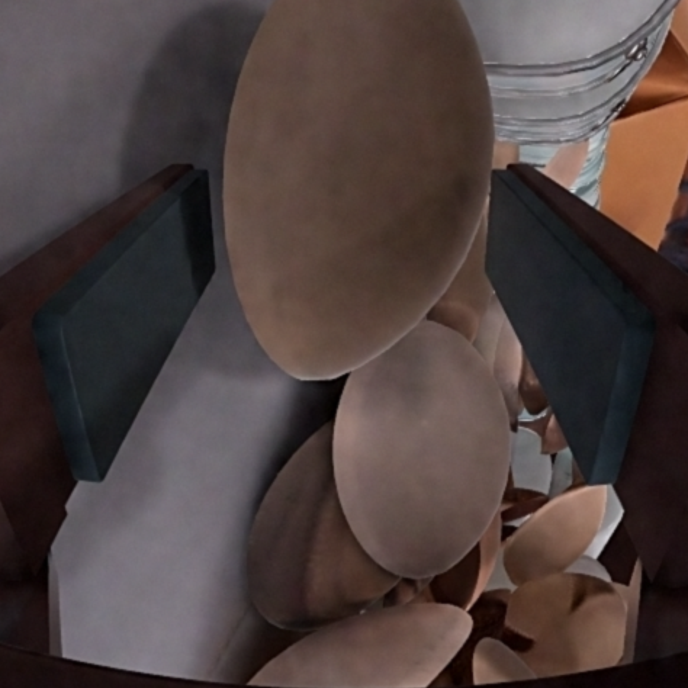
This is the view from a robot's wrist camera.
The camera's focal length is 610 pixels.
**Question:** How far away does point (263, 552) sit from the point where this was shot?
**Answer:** 0.167 m

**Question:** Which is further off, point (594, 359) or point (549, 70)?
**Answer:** point (549, 70)

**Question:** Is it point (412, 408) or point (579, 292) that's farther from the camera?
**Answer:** point (412, 408)

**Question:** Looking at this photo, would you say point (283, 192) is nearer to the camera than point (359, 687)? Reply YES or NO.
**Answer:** YES

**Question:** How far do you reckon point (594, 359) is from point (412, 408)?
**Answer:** 0.123 m

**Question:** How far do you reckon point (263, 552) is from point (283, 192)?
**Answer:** 0.117 m

